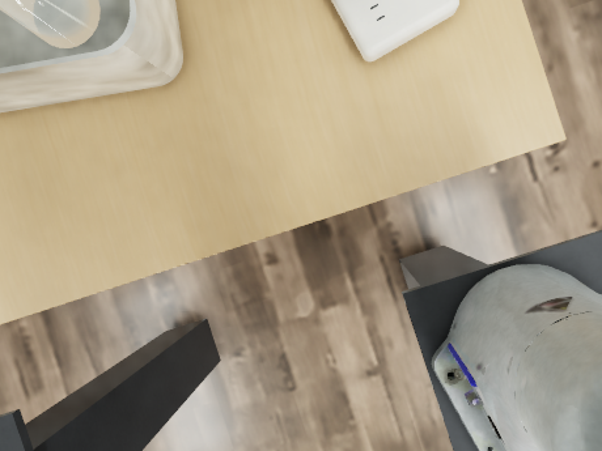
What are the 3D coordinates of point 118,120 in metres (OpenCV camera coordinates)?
(-0.188, -0.108, 0.535)

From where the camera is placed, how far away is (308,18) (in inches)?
20.07

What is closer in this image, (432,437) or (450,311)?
(450,311)

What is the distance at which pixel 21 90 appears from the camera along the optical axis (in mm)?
456

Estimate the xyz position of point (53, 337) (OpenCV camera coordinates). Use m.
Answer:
(-0.654, 0.297, 1.371)

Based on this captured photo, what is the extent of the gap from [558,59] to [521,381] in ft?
3.630

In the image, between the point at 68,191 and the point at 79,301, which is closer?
the point at 68,191

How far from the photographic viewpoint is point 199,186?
1.733 ft

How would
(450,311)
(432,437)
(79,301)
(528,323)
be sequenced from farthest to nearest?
(79,301), (432,437), (450,311), (528,323)

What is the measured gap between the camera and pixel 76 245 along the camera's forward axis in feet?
1.788

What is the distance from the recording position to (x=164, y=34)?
45.1 cm

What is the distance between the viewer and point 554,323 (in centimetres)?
34.4

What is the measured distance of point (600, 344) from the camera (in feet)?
0.931

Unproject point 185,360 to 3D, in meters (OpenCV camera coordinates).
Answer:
(-0.246, 0.287, 1.099)

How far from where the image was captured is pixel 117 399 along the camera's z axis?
81.0 cm

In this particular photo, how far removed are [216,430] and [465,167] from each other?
3.571 ft

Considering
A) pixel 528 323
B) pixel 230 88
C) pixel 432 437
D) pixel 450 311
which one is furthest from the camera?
pixel 432 437

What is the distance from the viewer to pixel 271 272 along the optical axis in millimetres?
1301

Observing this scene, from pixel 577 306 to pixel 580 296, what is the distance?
4.2 cm

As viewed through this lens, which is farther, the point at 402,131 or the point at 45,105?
the point at 45,105

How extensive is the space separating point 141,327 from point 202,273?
0.704 ft

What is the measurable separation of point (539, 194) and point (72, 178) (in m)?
1.062

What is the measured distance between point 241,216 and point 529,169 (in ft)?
3.074
